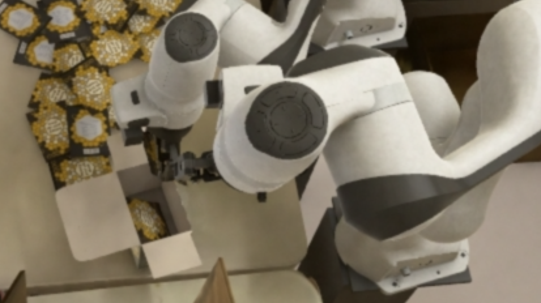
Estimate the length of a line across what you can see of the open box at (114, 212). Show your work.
True span ≈ 19.8 cm
Edge pixels: (64, 228), (178, 193)
Span in the image = √((178 - 64)² + (228 - 193)²) = 119 px
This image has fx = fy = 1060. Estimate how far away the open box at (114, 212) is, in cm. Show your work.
Depth = focal length · true span / span in the image = 1060 · 19.8 / 119 = 176.4 cm
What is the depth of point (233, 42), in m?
1.410
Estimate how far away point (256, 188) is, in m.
1.042
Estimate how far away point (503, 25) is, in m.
1.072
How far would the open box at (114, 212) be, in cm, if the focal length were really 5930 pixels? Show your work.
Depth = focal length · true span / span in the image = 5930 · 19.8 / 119 = 986.7 cm
